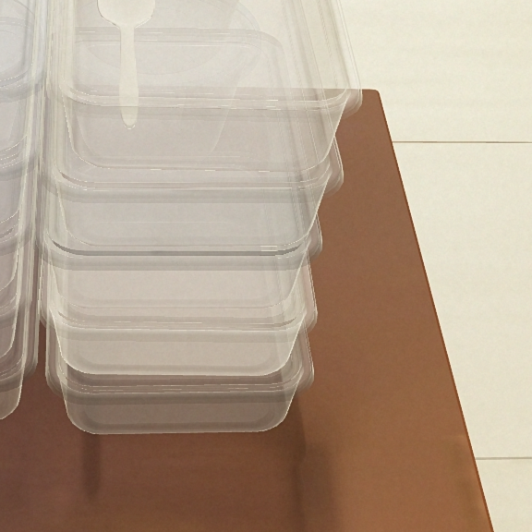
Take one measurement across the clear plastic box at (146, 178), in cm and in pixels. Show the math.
Physical size ≈ 10.9 cm
Edges: (39, 160), (317, 208)
Apparent size = √((317 − 39)² + (208 − 160)²) = 282 px
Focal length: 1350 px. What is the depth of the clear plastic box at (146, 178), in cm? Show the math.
Distance = focal length × physical size / apparent size = 1350 × 10.9 / 282 = 52.2 cm
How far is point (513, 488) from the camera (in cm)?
96.6
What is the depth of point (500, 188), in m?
1.237
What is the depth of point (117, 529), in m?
0.570
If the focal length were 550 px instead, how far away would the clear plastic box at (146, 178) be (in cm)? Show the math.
Distance = focal length × physical size / apparent size = 550 × 10.9 / 282 = 21.3 cm
